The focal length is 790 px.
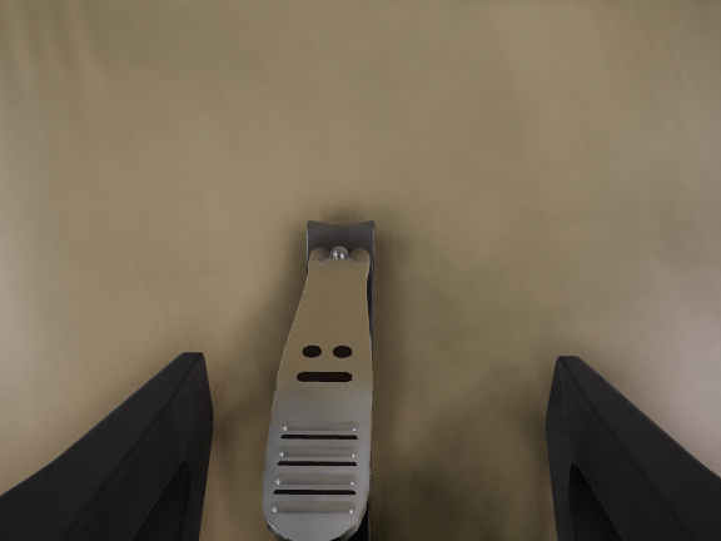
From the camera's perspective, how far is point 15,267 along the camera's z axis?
4.92 inches

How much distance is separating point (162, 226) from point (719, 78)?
0.094m

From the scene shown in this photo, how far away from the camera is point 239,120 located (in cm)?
12.8

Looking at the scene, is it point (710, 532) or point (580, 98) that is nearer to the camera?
point (710, 532)

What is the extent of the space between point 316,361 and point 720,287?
0.236 ft

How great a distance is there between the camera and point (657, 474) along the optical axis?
75 mm

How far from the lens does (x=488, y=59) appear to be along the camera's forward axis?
12.9 centimetres

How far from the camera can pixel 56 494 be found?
72mm

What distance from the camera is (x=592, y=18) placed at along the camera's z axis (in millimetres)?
130

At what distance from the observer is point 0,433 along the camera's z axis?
4.76 inches

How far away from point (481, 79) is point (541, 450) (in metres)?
0.060

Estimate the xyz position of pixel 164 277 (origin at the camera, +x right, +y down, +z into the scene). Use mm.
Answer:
(-31, 1, 124)

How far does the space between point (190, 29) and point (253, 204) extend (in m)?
0.032

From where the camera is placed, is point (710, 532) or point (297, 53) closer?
point (710, 532)

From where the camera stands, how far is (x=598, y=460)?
8.8 centimetres

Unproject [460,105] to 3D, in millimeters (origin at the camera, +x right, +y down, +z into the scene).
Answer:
(16, -27, 128)
